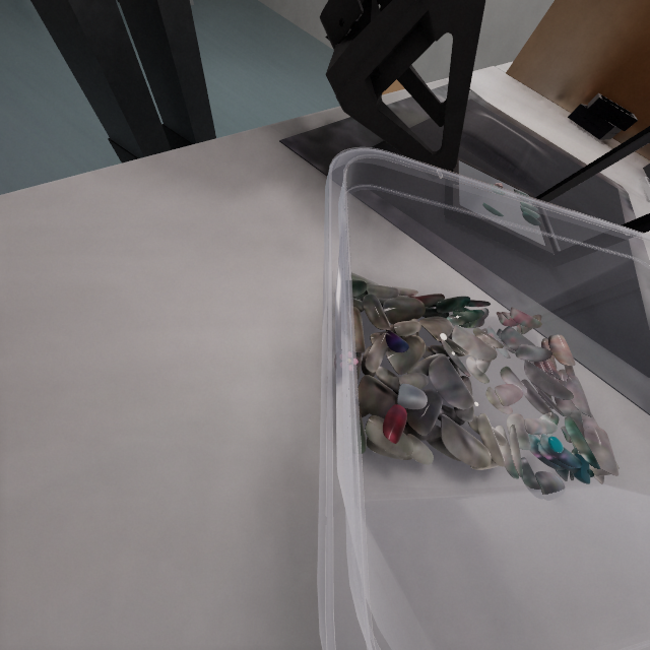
Estimate the camera's range to the black box at (579, 117).
Answer: 46.6 centimeters
Depth of the dark red nail at (393, 433) from the viewer?
Answer: 6.7 centimeters
Point (47, 403) — depth?
Answer: 6.0 centimeters
Give me the range from the camera to point (49, 11).
Answer: 21.0 centimeters
Find the depth of point (538, 64).
Answer: 51.4 centimeters
Find the depth of point (395, 82).
Answer: 110.4 centimeters
Report the depth value at point (103, 335).
Answer: 7.1 centimeters
